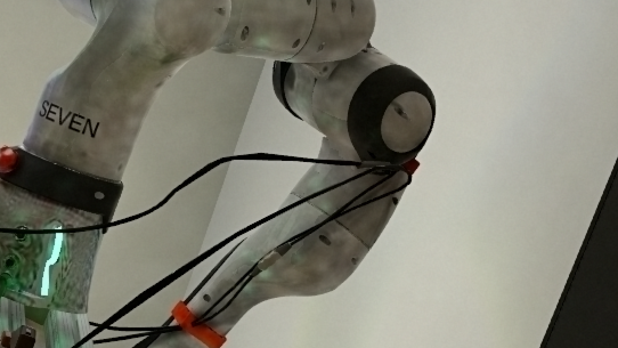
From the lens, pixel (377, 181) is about 3.2 meters away.
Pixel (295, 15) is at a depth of 3.1 meters.
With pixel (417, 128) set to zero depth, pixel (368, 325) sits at 1.5 meters.
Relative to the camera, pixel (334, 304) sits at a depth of 4.8 meters.
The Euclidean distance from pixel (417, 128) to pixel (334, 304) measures 1.7 meters.
